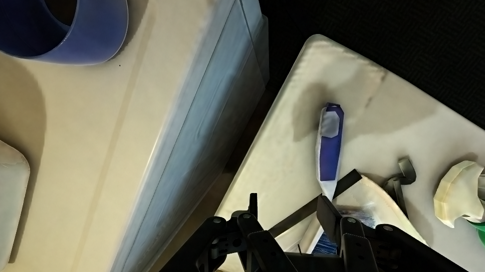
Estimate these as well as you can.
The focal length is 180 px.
Q1. How far the fingers are from the spot at x=256, y=38 (millimeters)?
A1. ~300 mm

Q2. If I'm looking through this camera, how far away is the long thin black rod @ x=396, y=180 (millimeters)?
A2. ~250 mm

Q3. does the spot at x=466, y=191 fall within 400 mm of gripper tips
A3. yep

Q4. how far left-right is the long thin black rod @ x=396, y=180 relative to the hand
Use millimeters.
A4. right by 165 mm

